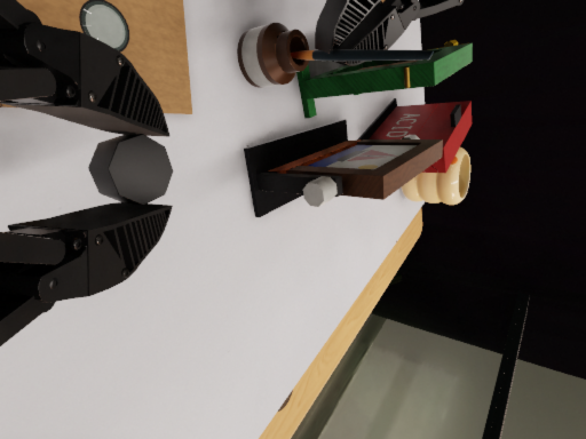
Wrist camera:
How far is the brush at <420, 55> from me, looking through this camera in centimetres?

about 22.8 cm

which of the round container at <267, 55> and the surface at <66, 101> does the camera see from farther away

the round container at <267, 55>

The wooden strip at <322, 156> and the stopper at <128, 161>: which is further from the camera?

the wooden strip

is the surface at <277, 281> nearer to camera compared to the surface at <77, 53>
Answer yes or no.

no

